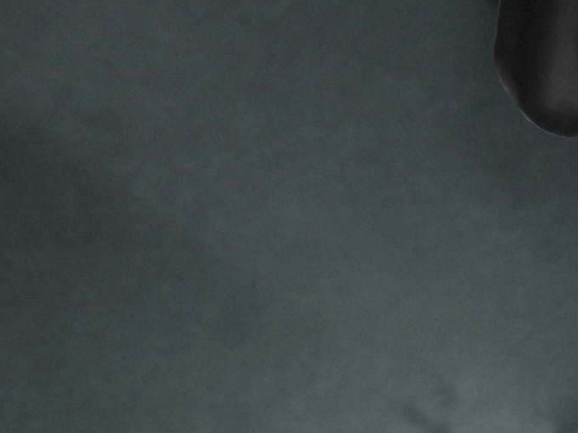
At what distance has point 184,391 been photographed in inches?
20.51

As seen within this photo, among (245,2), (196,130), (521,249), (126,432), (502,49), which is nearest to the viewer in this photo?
(502,49)

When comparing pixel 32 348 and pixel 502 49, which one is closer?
pixel 502 49

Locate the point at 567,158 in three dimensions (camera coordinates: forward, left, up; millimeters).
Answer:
(463, -135, 28)

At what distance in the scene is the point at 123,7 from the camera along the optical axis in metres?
0.408

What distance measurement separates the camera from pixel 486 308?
0.506 m

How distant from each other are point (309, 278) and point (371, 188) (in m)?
0.060

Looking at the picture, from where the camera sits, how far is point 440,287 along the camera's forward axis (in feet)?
1.630

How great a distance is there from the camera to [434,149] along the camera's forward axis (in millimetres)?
455

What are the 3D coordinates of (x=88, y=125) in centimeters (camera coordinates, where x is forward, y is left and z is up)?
(43.5, 9.4, 4.3)

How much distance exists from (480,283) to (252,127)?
151 mm

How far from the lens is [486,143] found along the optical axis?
1.494ft

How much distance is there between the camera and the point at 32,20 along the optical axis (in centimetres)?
40.8

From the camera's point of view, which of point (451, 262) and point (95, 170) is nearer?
point (95, 170)

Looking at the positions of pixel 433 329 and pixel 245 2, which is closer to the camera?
pixel 245 2

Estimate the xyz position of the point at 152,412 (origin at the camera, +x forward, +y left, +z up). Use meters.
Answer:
(0.527, 0.077, -0.111)

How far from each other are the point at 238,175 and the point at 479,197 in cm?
12.0

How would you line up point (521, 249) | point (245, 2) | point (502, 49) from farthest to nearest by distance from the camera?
point (521, 249) → point (245, 2) → point (502, 49)

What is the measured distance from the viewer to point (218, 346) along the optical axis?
0.507 metres

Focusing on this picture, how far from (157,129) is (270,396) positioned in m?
0.175

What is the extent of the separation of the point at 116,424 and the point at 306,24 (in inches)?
10.03

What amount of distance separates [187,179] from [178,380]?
12.6 centimetres

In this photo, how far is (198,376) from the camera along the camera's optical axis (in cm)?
51.6
